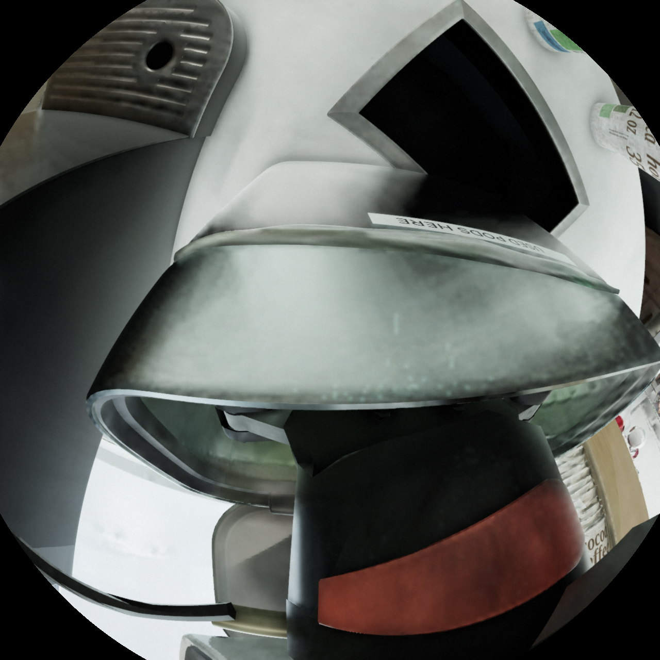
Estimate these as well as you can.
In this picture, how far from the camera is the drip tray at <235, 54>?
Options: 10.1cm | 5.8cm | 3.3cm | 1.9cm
10.1cm
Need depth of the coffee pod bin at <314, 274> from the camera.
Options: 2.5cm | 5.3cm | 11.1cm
5.3cm
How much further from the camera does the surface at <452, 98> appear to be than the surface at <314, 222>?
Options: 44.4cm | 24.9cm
24.9cm
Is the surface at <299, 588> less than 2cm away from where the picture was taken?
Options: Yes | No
No
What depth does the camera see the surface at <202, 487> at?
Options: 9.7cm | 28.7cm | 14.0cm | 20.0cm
9.7cm
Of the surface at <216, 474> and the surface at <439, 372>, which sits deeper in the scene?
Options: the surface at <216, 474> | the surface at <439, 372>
the surface at <216, 474>
